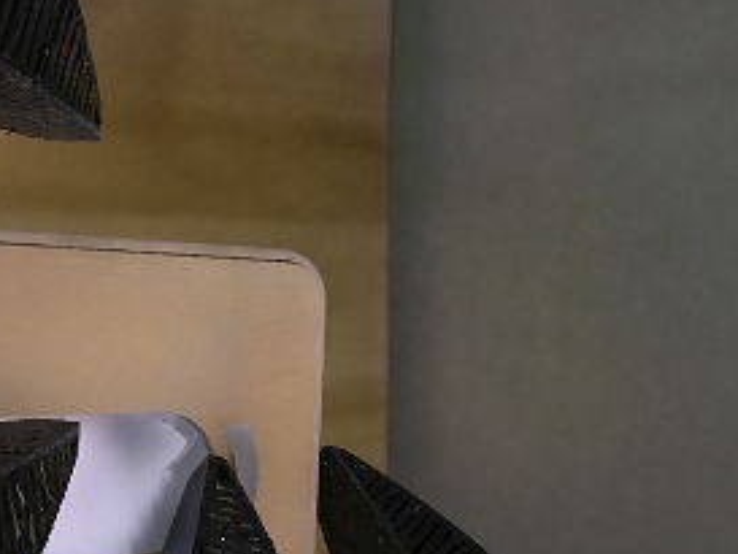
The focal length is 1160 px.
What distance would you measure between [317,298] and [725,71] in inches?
8.01

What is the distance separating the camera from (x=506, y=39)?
0.52 meters

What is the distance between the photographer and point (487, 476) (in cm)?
51.9

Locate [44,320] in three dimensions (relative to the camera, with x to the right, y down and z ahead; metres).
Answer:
(-0.065, 0.009, 0.243)

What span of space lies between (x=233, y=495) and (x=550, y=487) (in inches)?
10.15

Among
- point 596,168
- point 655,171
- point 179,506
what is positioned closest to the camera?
point 179,506

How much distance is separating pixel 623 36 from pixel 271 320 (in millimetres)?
240

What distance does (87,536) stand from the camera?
10.03 inches

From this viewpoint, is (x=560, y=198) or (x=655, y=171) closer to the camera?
(x=655, y=171)

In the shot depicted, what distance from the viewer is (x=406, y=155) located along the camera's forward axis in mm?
587

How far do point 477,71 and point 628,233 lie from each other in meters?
0.13

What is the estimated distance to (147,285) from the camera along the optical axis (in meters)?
0.26

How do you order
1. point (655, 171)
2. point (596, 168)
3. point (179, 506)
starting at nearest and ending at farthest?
point (179, 506) < point (655, 171) < point (596, 168)

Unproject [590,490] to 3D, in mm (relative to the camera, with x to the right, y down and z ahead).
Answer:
(90, 87, 472)

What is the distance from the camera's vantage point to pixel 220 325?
0.27 m

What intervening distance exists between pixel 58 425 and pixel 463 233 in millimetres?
366

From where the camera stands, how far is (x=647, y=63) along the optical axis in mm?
445

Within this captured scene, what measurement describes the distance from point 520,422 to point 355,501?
0.23 m

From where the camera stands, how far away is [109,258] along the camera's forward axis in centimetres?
25.2

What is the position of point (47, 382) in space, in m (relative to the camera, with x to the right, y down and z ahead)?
(-0.064, 0.021, 0.244)

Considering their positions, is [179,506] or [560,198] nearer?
[179,506]

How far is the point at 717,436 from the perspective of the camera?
42.1 centimetres
